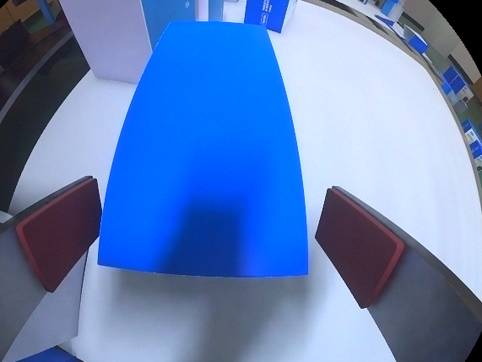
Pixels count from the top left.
### Along the gripper's axis, how far is the box at x=270, y=0 ahead of the jaws?
Roughly 25.1 cm.

### how far left right up down to get on the box at x=270, y=0
Right: 8.9 cm; up: 26.0 cm.

### Tell me the along-axis distance from the gripper's tips to point x=227, y=46.
Roughly 5.2 cm.

### Okay so which is closer to the fingers, point x=191, y=309 or point x=67, y=112?
Point x=191, y=309.

